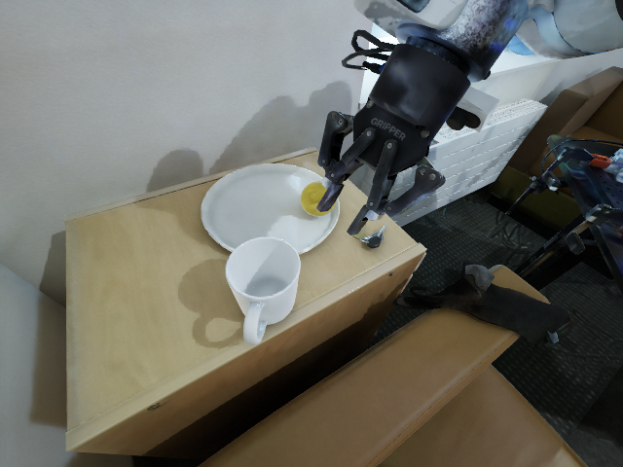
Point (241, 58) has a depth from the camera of 55.4 centimetres.
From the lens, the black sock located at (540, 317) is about 43.1 centimetres away.
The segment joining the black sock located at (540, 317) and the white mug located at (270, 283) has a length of 44.6 centimetres.
